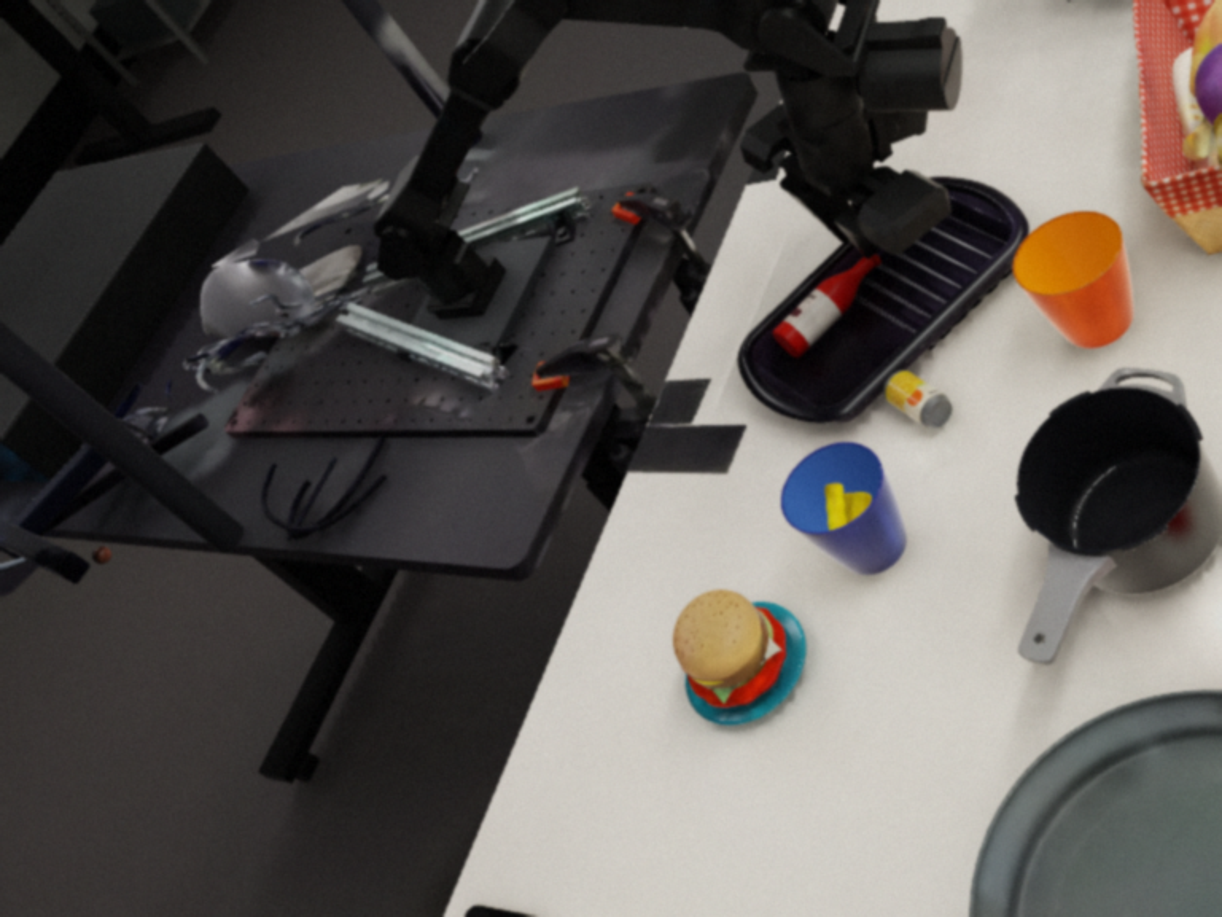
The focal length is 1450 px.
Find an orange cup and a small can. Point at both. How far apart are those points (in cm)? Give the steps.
Orange cup: pixel (1050, 268), depth ≈ 108.2 cm
Small can: pixel (901, 392), depth ≈ 111.3 cm
Difference in the image plane ≈ 13.9 cm
Depth difference = 111.3 − 108.2 = 3.1 cm
Total distance = √(difference in the image plane² + depth difference²) = √(13.9² + 3.1²) = 14.2 cm
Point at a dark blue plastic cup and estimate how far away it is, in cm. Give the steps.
Position in the image: (882, 526)
Edges: (800, 460), (903, 552)
Apparent span = √((903 − 800)² + (552 − 460)²) = 138 px
Real span ≈ 9.9 cm
Distance = focal length × real span ÷ apparent span = 1450 × 9.9 ÷ 138 = 104.0 cm
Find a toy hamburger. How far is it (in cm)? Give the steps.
Position in the image: (713, 647)
Edges: (716, 589), (716, 679)
Apparent span = 679 − 589 = 90 px
Real span ≈ 6.6 cm
Distance = focal length × real span ÷ apparent span = 1450 × 6.6 ÷ 90 = 106.3 cm
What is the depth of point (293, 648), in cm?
260.5
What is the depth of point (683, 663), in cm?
102.5
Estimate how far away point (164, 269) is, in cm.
184.7
